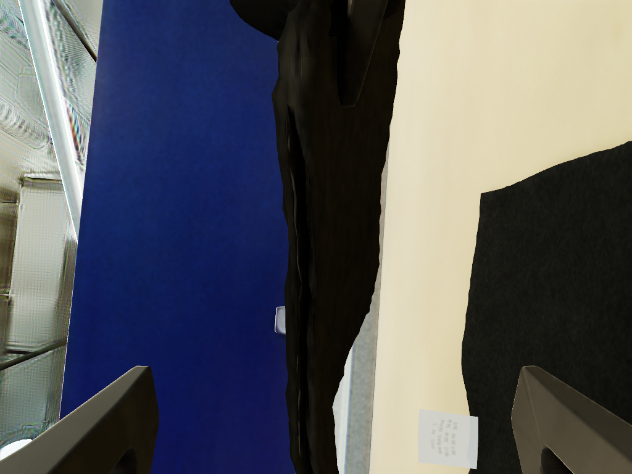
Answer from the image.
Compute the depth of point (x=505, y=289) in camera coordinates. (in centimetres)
38.9
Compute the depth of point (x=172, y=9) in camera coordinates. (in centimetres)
79.2
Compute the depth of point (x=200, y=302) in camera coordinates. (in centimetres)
77.3
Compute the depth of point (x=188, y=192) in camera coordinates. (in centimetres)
78.0
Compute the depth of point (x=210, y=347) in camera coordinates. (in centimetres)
77.1
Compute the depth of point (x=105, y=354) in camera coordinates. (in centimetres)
74.8
